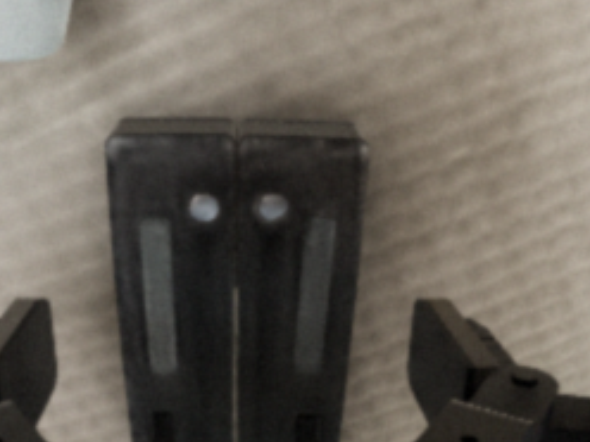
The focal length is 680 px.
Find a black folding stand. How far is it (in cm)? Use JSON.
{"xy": [201, 350], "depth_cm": 17.5}
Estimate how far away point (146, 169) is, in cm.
15.2
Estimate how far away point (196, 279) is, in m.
0.165
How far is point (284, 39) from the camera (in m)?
0.158
